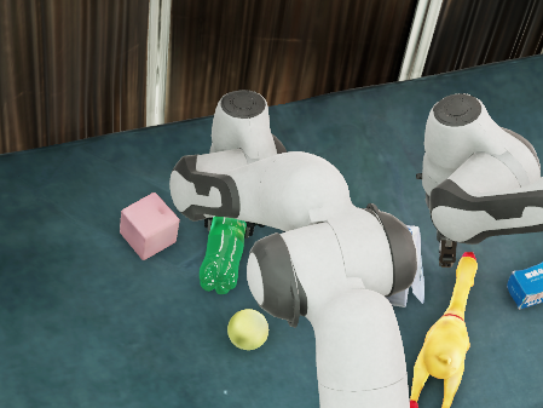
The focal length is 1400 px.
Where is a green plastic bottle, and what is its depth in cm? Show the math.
Position in the image: (225, 247)
Edge pixels: (205, 252), (240, 258)
Apparent size = sqrt((240 - 205)^2 + (258 - 252)^2) = 36 px
True size: about 5.9 cm
Distance from the camera = focal length * true size / apparent size = 1400 * 5.9 / 36 = 229.4 cm
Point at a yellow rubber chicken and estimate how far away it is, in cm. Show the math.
Position in the image: (443, 339)
Edge pixels: (428, 331), (469, 345)
Apparent size = sqrt((469 - 428)^2 + (345 - 331)^2) = 43 px
True size: about 7.1 cm
Distance from the camera = focal length * true size / apparent size = 1400 * 7.1 / 43 = 231.2 cm
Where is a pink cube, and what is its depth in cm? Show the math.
Position in the image: (151, 216)
Edge pixels: (132, 204), (166, 247)
Apparent size = sqrt((166 - 132)^2 + (247 - 204)^2) = 55 px
True size: about 9.6 cm
Distance from the camera = focal length * true size / apparent size = 1400 * 9.6 / 55 = 244.4 cm
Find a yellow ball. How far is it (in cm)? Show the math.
Position in the image: (252, 328)
Edge pixels: (227, 329), (268, 329)
Apparent size = 268 - 227 = 41 px
True size: about 6.6 cm
Distance from the camera = focal length * true size / apparent size = 1400 * 6.6 / 41 = 225.4 cm
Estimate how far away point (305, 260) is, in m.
1.725
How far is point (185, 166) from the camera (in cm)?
208.9
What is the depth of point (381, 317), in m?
1.679
